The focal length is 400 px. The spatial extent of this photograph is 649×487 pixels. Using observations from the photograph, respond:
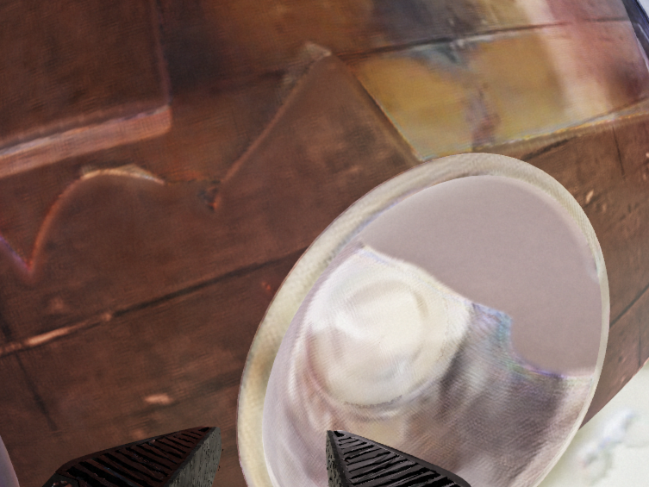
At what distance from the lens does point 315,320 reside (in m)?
0.21

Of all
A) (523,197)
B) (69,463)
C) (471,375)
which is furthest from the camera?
(471,375)

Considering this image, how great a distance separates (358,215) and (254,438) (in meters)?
0.08

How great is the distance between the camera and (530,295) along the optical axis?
7.84 inches

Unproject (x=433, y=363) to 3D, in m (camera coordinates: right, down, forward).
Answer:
(0.066, 0.074, 0.233)

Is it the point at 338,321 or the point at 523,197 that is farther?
the point at 338,321

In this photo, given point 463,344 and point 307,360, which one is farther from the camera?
point 463,344

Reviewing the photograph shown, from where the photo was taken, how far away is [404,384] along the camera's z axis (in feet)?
0.75

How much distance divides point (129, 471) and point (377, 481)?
0.06 metres

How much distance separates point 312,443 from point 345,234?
119mm

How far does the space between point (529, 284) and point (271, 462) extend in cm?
15.4

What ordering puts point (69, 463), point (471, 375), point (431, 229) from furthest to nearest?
point (471, 375), point (431, 229), point (69, 463)

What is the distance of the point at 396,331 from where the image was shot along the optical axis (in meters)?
0.22

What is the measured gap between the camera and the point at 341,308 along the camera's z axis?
212 millimetres

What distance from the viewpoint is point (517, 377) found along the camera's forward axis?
0.20 m

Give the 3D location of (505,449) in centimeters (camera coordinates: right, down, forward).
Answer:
(9.8, 11.4, 18.6)

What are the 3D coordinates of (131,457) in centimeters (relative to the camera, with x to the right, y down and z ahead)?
(-4.6, 5.4, 8.2)

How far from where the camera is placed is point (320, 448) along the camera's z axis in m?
0.18

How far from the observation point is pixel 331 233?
0.12 m

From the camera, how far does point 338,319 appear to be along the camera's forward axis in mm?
212

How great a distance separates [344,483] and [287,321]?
5.1 cm

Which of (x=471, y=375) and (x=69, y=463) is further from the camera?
(x=471, y=375)

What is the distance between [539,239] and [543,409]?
0.308 ft
